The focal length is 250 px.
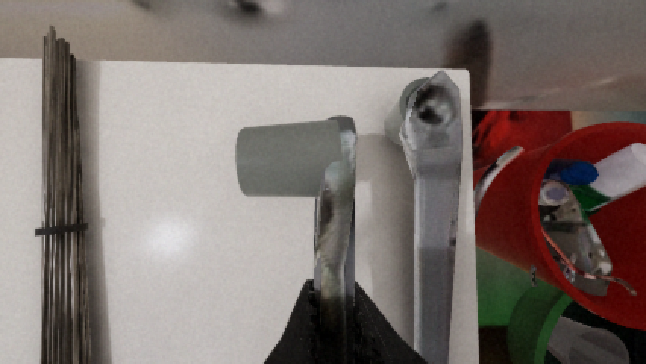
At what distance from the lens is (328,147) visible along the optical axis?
80mm

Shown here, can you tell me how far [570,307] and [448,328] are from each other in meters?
0.50

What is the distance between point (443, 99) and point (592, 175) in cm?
34.5

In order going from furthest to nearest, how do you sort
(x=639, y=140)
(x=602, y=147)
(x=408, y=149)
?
(x=602, y=147) → (x=639, y=140) → (x=408, y=149)

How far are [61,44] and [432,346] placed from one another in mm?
271

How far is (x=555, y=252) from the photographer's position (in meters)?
0.34

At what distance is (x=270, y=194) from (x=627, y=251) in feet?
1.85

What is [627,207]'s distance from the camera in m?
0.40

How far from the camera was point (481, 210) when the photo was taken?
421 mm

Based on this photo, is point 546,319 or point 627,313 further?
point 546,319

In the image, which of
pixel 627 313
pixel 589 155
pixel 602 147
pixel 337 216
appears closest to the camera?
pixel 337 216

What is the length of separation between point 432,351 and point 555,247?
1.013 ft

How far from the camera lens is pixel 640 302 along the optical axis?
1.085 feet

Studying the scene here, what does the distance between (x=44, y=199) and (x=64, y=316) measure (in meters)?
0.06

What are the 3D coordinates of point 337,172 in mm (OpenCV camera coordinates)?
(4, -3, 79)

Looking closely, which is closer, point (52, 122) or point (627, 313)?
point (52, 122)

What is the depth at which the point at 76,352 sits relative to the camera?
12.9 cm

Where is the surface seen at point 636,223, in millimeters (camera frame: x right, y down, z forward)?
(460, 61, 389)

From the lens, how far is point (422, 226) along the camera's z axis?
0.423 feet

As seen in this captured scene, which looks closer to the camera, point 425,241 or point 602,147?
point 425,241

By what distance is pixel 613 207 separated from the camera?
0.41m

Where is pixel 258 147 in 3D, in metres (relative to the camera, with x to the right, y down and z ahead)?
(-0.021, -0.011, 0.080)

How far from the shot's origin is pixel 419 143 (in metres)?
0.12
